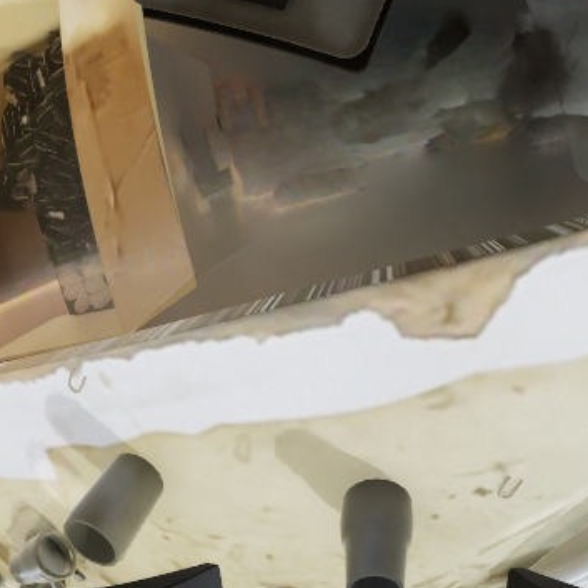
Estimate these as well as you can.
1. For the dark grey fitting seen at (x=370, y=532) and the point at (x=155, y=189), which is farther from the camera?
The point at (x=155, y=189)
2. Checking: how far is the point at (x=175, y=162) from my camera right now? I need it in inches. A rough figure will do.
27 in
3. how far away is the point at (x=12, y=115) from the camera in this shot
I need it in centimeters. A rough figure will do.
61 cm
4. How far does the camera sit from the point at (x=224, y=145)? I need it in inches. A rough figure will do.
36 in
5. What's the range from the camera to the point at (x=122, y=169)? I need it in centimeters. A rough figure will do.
42 cm
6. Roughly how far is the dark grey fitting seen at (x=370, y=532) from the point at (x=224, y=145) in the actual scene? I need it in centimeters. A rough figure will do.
86 cm
